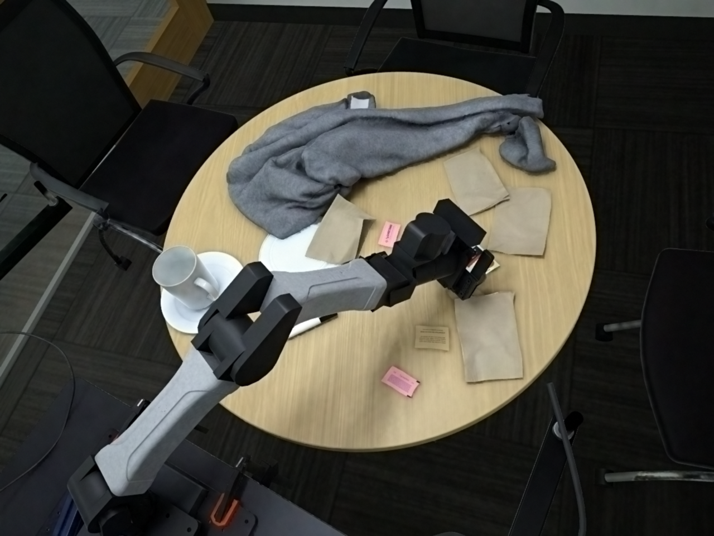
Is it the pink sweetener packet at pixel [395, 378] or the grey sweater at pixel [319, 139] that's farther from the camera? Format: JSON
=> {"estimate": "grey sweater"}
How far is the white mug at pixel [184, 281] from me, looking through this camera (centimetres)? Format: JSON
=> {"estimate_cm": 100.0}
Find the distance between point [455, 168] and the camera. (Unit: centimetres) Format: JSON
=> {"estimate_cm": 116.0}
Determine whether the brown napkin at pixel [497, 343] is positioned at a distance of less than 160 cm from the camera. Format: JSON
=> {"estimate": true}
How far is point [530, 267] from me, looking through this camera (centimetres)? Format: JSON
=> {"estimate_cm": 101.8}
